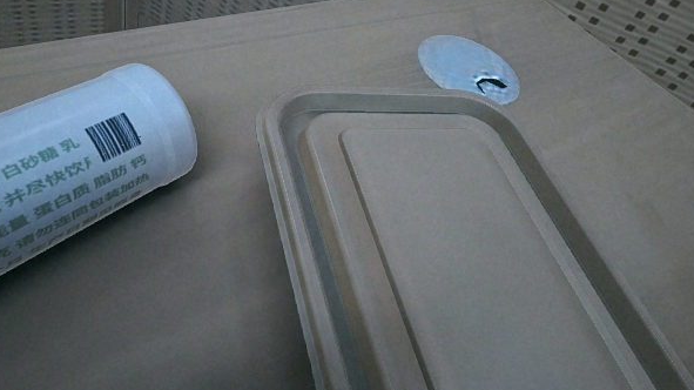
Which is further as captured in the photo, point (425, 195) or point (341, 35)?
point (341, 35)

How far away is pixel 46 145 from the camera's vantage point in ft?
0.581

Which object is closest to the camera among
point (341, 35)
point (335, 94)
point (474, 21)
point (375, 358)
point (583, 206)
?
point (375, 358)

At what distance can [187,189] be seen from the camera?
0.245 metres

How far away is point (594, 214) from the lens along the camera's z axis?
1.051ft

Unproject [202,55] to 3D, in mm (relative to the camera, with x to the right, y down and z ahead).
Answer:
(-85, -81, 308)

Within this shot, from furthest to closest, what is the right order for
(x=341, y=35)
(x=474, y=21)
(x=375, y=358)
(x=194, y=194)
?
(x=474, y=21)
(x=341, y=35)
(x=194, y=194)
(x=375, y=358)

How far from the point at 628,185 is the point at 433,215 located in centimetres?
21.7

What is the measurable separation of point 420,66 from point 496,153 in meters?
0.157

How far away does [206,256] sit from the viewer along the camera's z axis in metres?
0.226

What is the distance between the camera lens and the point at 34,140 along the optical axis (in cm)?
17.6

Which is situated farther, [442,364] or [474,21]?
[474,21]

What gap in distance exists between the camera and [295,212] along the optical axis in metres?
0.177

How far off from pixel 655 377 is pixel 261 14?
293 millimetres

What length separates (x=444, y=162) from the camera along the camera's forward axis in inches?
8.31

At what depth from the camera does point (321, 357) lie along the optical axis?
0.492 feet

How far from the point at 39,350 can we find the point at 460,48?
32.5 cm

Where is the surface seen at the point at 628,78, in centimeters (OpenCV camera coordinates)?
(23.0, -9.6, 44.6)

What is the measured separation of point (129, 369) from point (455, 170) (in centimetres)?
14.0

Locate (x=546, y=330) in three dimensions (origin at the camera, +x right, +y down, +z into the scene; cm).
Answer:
(6.2, 4.2, 17.3)

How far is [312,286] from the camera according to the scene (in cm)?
16.1

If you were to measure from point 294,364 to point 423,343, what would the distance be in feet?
0.230

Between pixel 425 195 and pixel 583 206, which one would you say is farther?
pixel 583 206
